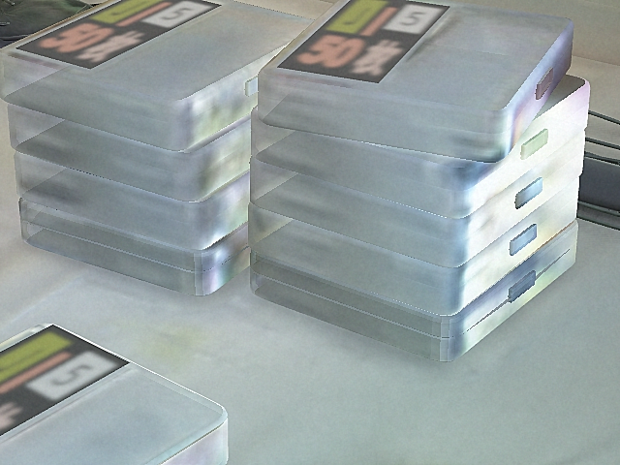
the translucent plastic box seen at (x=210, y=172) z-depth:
19.9 inches
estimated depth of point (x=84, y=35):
21.1 inches
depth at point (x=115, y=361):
18.2 inches
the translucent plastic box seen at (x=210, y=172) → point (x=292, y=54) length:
1.7 inches
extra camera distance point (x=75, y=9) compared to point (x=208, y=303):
6.9 inches
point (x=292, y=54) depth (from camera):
19.3 inches
